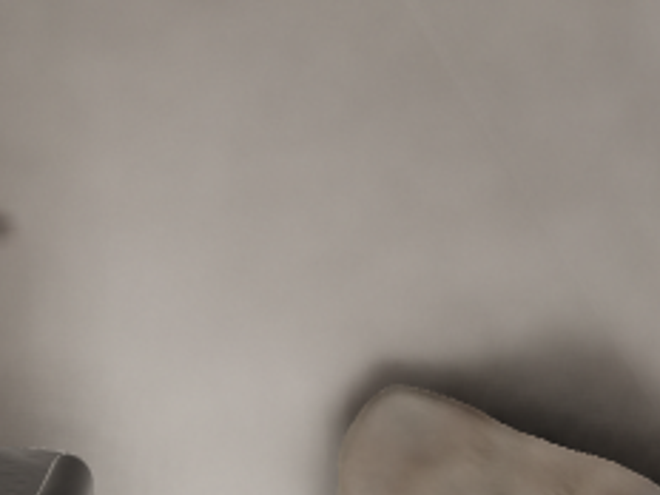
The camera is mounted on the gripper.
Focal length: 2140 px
Measured from the camera, the surface at column 189, row 268 is 0.132 m away.
Measured from the camera, the surface at column 229, row 38 is 0.129 m away.
Measured from the camera, the surface at column 465, row 487 is 0.129 m away.
Measured from the camera, the surface at column 368, row 342 is 0.133 m away.
Measured from the camera, the surface at column 155, row 445 is 0.135 m away.
Measured from the camera, the surface at column 652, row 58 is 0.127 m away.
